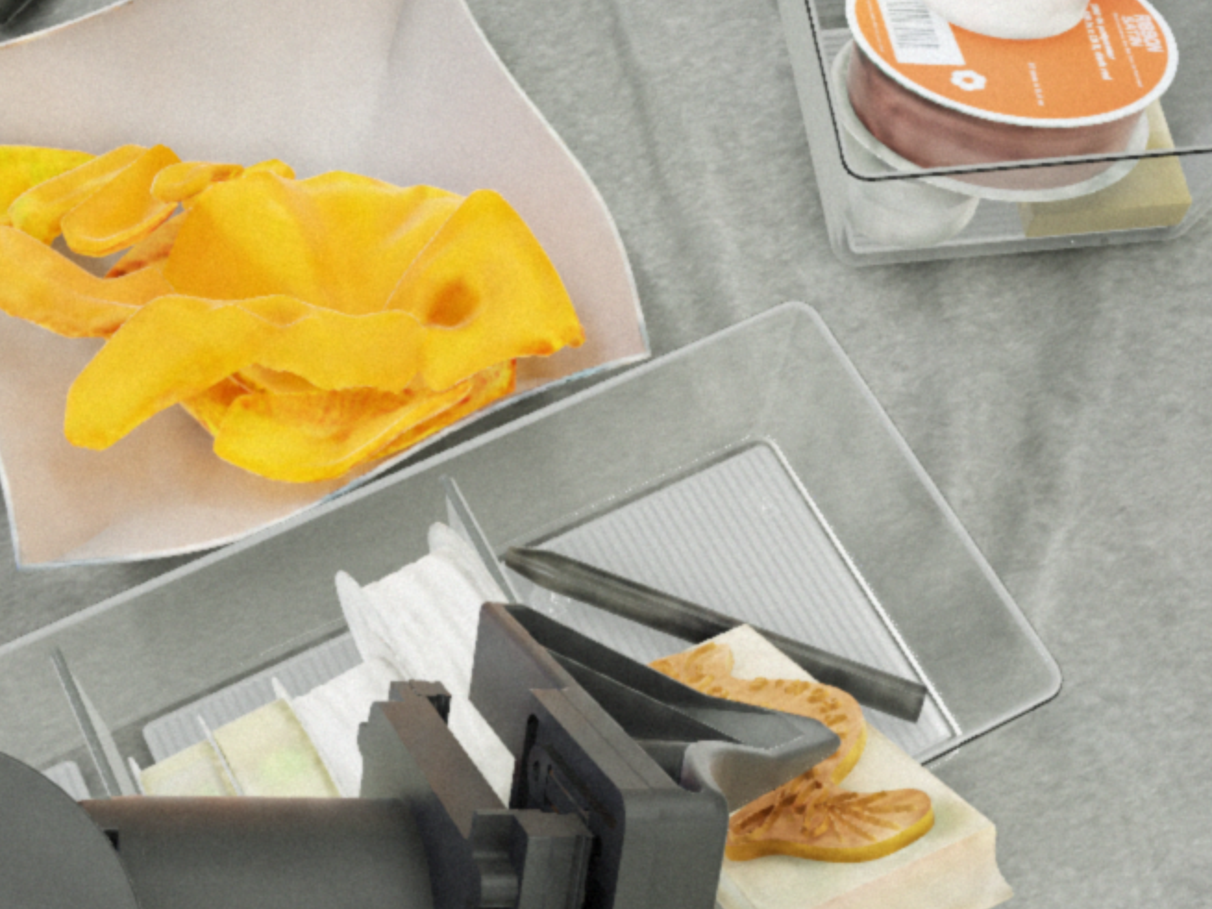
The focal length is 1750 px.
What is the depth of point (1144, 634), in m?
0.498
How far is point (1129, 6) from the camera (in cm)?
53.9
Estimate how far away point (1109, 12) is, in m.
0.536
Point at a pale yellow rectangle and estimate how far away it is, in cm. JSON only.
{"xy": [261, 750], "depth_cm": 40.0}
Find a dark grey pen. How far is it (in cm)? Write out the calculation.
Location: (866, 685)
Opposite edges: (505, 555), (922, 706)
Apparent size = sqrt((922 - 505)^2 + (706 - 555)^2) = 443 px
True size ≈ 12.1 cm
Depth = focal length * true size / apparent size = 1750 * 12.1 / 443 = 47.8 cm
